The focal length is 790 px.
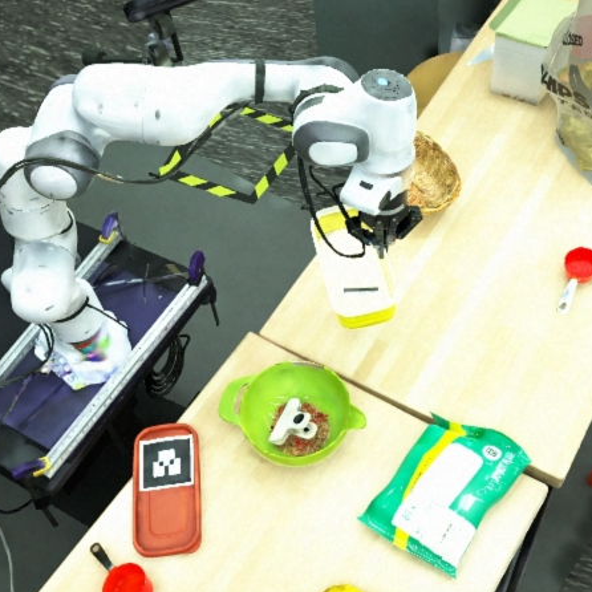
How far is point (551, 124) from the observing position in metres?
1.739

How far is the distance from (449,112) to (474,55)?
0.667 feet

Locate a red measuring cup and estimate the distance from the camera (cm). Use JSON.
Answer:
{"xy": [575, 267], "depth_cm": 149.9}

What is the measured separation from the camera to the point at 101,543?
1.290m

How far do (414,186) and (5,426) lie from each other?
101.2 cm

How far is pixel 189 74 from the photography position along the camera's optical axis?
1.129 meters

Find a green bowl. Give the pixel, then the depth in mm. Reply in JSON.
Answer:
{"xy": [262, 409], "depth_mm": 1377}

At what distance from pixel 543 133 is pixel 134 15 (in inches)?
35.03

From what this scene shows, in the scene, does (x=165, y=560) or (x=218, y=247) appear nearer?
(x=165, y=560)

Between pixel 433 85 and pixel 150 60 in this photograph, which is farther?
pixel 433 85

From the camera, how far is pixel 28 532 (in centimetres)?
235.9

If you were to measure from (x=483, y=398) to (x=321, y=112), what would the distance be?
1.898ft

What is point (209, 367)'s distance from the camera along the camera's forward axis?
263.6 cm

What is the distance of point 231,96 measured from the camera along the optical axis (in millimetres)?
1200

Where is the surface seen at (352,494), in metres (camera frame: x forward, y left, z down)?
(1.295, -0.092, 0.326)

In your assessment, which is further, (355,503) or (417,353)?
(417,353)

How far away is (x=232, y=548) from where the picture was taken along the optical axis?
4.137 feet

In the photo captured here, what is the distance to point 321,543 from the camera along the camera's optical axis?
1.251 m

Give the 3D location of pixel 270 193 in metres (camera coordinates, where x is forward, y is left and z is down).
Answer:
(3.078, 0.101, -0.398)
